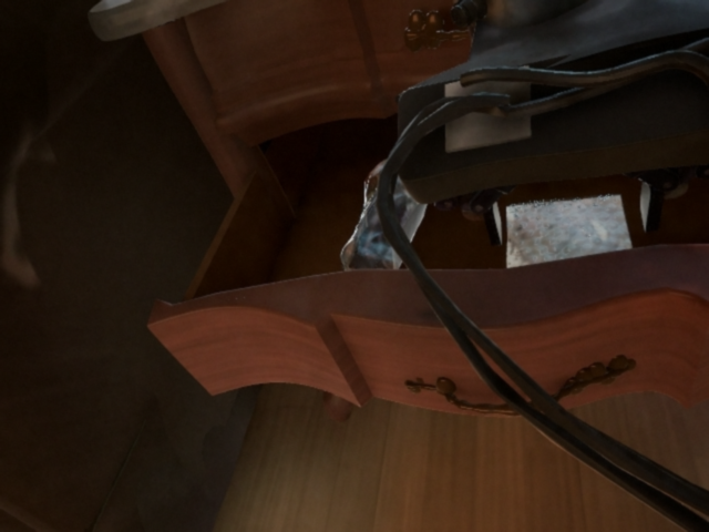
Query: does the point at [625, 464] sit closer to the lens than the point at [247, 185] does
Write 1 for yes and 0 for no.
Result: 1
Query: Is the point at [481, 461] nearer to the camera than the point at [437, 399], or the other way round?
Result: The closer one is the point at [437, 399].
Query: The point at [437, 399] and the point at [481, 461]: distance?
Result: 35.6 centimetres or so.
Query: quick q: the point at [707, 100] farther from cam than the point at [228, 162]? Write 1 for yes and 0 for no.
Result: 0
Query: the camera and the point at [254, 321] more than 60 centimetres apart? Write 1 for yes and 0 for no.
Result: 0
